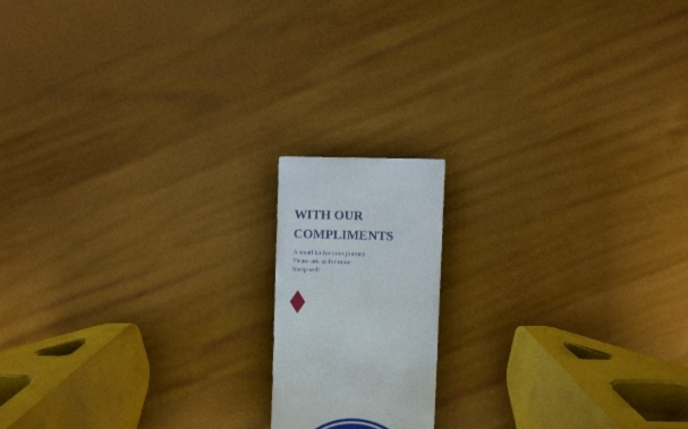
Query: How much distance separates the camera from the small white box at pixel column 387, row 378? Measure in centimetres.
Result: 9.4
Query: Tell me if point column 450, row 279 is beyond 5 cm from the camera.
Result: yes
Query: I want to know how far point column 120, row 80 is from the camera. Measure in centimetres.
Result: 10.9
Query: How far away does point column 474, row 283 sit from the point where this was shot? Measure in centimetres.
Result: 10.8
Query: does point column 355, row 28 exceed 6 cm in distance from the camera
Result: yes
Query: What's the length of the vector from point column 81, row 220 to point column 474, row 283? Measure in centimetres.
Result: 8.1
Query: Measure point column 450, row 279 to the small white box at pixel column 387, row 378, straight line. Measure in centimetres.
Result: 2.5
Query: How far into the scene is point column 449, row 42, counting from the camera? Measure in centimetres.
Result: 10.7
